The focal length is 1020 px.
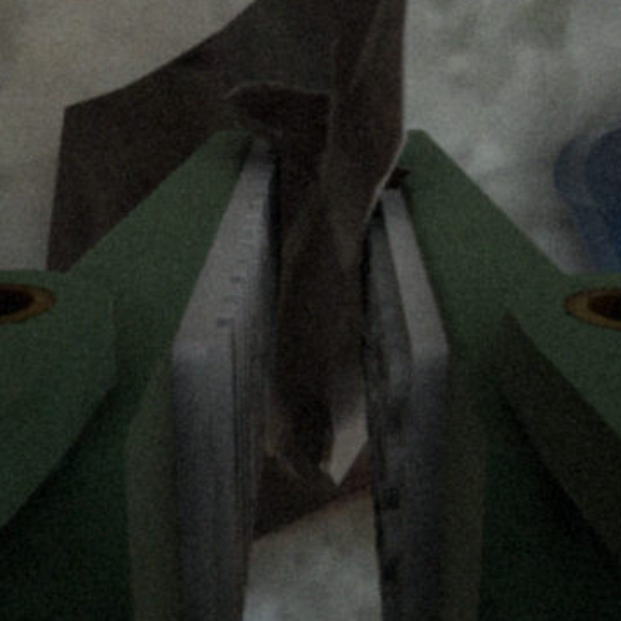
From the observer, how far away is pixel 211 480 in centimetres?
5.8

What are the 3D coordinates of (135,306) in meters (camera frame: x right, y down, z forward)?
(-0.010, 0.000, 0.059)

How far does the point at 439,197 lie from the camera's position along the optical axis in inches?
3.36

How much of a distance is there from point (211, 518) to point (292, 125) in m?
0.045

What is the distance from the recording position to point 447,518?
0.056 m

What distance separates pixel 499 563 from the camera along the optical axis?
0.043m

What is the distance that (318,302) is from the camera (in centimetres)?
10.0

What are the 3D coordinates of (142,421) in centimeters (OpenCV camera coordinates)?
(-0.8, 0.5, 4.7)

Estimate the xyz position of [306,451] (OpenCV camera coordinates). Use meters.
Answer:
(-0.001, 0.019, 0.138)

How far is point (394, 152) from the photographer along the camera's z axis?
0.266ft

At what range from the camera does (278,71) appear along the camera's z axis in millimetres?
125

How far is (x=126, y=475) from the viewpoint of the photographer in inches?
1.70

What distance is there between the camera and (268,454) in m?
0.130
